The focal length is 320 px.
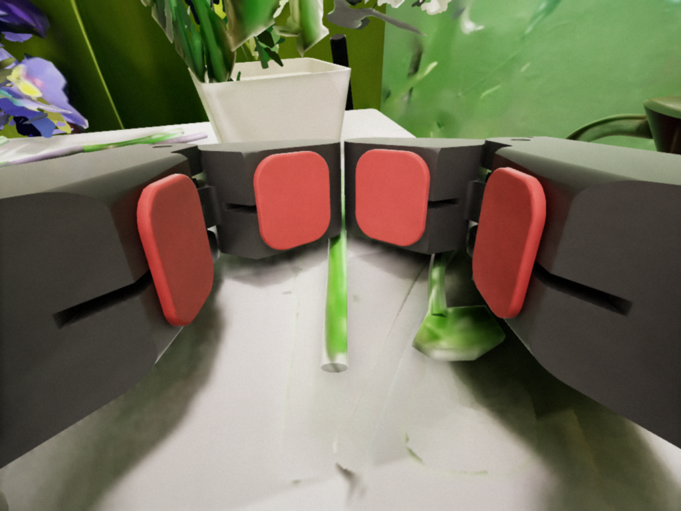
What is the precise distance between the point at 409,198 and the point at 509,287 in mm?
50

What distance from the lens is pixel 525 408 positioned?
88 mm

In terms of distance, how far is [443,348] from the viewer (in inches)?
3.81

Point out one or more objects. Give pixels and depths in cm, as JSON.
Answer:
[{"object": "white flowering tree", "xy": [339, 16], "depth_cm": 32.1}, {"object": "white pot", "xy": [288, 101], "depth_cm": 19.3}]

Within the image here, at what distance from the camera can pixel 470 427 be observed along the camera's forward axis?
0.276ft

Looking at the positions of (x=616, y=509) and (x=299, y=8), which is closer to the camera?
(x=616, y=509)

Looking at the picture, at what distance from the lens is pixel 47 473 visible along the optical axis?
0.078 m

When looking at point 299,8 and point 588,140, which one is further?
point 588,140

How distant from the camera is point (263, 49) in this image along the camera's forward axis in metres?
0.199

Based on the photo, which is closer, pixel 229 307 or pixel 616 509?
pixel 616 509

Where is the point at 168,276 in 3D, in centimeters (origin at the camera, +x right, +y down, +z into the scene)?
(-3.7, 0.4, 6.8)

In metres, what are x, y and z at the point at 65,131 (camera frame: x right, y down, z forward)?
(-0.242, -0.109, 0.278)

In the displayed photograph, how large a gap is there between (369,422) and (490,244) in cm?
5.7

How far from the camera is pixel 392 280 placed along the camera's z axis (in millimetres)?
129

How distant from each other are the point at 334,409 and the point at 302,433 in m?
0.010

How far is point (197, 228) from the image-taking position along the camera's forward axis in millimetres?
84

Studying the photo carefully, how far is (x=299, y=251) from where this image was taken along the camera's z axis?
14.5cm
